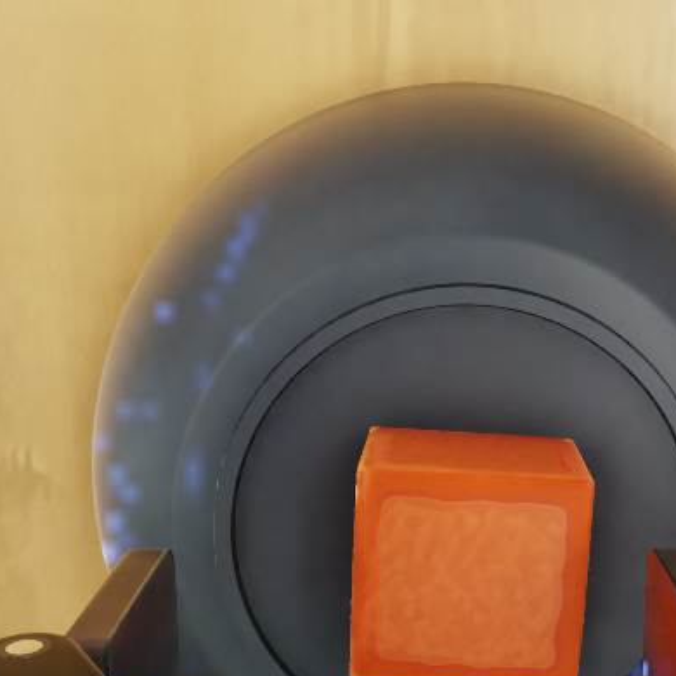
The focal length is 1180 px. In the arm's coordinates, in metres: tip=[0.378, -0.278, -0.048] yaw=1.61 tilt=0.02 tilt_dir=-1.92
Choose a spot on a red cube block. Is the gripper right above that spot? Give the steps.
Red cube block: at (503, 581)
Going straight down, the gripper lands at: (409, 583)
Gap right in the picture ~ 0.015 m
Gap up in the picture ~ 0.000 m
Picture right, in the arm's axes = (cos(yaw), sin(yaw)) = (cos(1.61), sin(1.61)) = (-0.039, 0.999)
Picture up, in the arm's axes = (-sin(yaw), cos(yaw)) = (-0.999, -0.039)
Move = gap right * picture right + gap up * picture up = 0.015 * (-0.039, 0.999) + 0.000 * (-0.999, -0.039) = (-0.001, 0.015) m
New position = tip + move = (0.378, -0.278) + (-0.001, 0.015) = (0.377, -0.263) m
Distance to move = sqrt((-0.001)**2 + 0.015**2) = 0.015 m
Lined up (within 0.02 m)? 0.015 < 0.02, so yes
